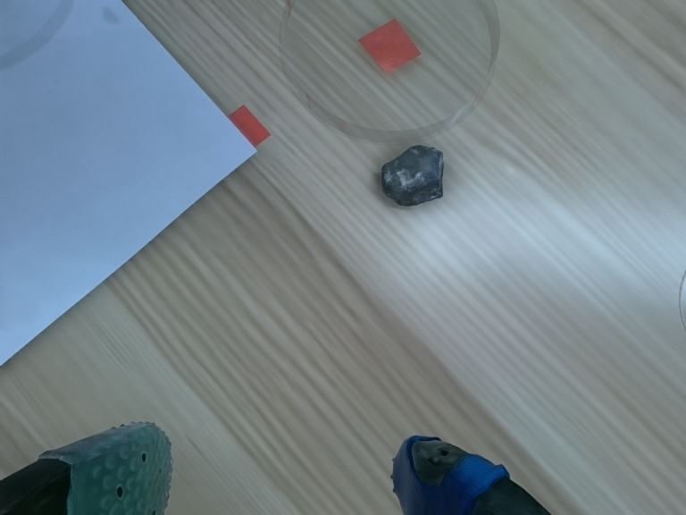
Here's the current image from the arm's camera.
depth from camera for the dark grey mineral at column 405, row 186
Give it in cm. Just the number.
20.8
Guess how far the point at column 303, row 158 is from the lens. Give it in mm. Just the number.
222
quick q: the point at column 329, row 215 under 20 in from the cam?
Yep
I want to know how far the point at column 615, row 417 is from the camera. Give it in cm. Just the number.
20.6
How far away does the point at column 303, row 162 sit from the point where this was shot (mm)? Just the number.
222
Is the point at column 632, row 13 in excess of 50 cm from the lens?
Nope
